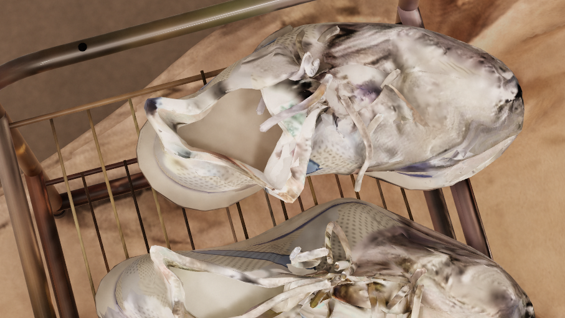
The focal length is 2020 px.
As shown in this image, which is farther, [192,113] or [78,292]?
[78,292]

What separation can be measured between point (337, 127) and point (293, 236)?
0.261ft

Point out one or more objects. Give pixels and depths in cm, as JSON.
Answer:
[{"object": "sneaker", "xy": [356, 103], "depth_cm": 128.4}, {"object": "shoe rack", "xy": [22, 221], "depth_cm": 133.9}]

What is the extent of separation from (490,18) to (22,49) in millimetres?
970

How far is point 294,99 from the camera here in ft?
4.070

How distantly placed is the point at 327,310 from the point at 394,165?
11.1 centimetres

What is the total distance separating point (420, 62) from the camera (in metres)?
1.310

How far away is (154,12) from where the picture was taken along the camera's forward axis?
99.32 inches

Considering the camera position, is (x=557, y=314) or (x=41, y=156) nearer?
(x=557, y=314)

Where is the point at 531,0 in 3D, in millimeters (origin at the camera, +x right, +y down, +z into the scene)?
(208, -132, 1686)

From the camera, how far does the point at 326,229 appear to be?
1.250 meters

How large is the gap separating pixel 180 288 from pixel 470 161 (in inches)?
8.85

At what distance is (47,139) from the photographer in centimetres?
248.7

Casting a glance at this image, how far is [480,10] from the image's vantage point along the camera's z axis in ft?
5.511

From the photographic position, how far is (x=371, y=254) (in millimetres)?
1274

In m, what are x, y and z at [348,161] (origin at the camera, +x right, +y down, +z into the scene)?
(0.042, 0.001, 1.279)

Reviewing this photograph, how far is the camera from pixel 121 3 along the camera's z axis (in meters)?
2.526

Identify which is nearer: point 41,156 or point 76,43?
point 76,43
